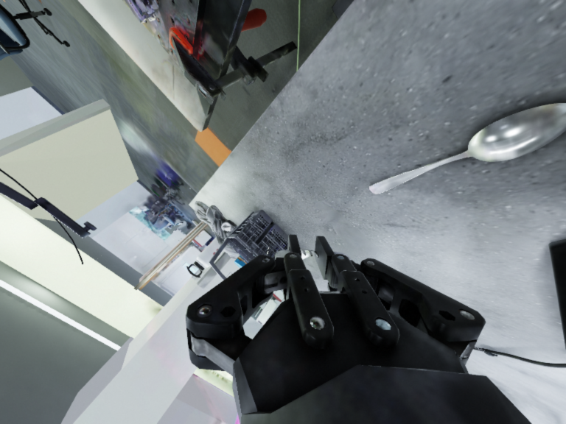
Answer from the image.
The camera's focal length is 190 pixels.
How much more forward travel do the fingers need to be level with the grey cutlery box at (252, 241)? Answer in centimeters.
35.1
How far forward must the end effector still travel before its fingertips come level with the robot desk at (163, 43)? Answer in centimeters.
21.9
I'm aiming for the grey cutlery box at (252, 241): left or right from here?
left
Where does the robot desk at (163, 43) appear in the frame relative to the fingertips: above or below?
Above.
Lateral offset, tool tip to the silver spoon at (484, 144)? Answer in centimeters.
right 16.0
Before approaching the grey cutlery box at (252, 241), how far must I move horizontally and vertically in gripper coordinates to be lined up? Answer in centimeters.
left 9.8, down 16.4
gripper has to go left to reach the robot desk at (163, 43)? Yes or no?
Yes.
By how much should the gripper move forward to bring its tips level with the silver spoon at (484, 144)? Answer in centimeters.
1.3
